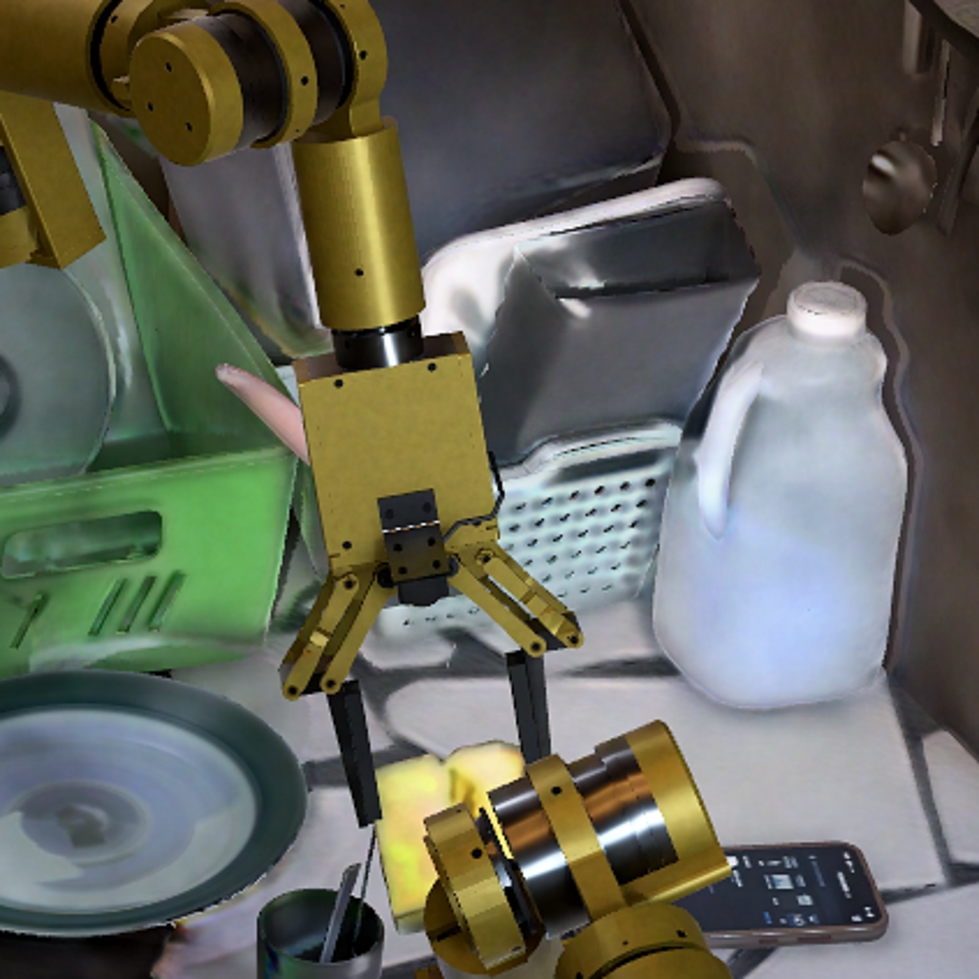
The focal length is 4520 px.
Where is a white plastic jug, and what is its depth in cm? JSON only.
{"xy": [785, 480], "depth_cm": 257.3}
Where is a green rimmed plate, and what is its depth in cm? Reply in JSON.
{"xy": [82, 792], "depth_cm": 254.3}
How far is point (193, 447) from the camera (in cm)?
279.0
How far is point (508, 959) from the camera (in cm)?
179.1
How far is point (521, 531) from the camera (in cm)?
267.4
